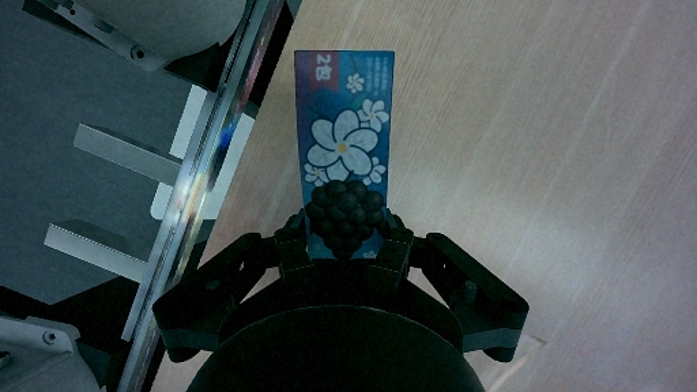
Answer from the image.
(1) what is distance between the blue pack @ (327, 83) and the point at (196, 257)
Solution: ~56.9 centimetres.
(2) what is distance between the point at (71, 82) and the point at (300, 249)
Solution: ~153.9 centimetres.
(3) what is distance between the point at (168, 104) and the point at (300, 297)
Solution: ~124.0 centimetres.
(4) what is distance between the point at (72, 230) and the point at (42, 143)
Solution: ~126.6 centimetres.
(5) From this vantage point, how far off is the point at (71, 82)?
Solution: ~95.3 centimetres.
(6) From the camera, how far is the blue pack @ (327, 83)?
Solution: ~12.2 centimetres.
